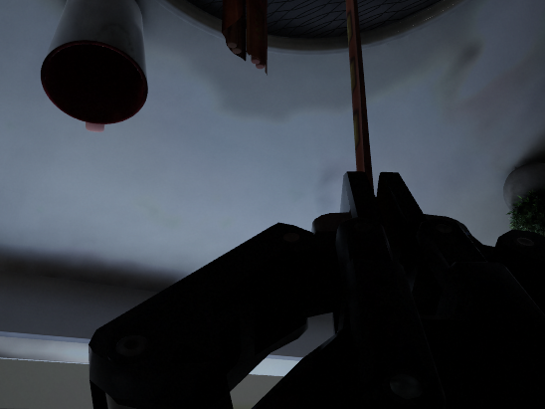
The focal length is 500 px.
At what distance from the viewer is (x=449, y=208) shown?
0.84 m

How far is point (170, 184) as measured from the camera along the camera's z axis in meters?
0.71

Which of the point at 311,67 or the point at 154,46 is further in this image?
the point at 311,67

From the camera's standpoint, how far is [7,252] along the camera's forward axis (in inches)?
31.13

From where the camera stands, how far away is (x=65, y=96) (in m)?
0.46

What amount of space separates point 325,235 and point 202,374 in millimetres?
61

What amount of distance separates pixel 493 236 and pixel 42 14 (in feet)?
2.68

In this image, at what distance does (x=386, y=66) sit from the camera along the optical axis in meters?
0.59

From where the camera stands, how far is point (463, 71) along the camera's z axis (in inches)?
24.17

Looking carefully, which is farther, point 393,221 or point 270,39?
point 270,39

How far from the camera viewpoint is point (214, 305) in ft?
0.31

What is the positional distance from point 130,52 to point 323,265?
14.27 inches

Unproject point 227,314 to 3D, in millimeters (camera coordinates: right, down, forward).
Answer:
(-9, 22, 100)

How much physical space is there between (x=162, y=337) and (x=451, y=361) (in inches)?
2.00

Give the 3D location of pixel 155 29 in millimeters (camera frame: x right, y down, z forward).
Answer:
(-120, -180, 524)

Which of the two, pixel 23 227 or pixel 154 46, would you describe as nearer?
pixel 154 46

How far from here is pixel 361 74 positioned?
0.633 feet
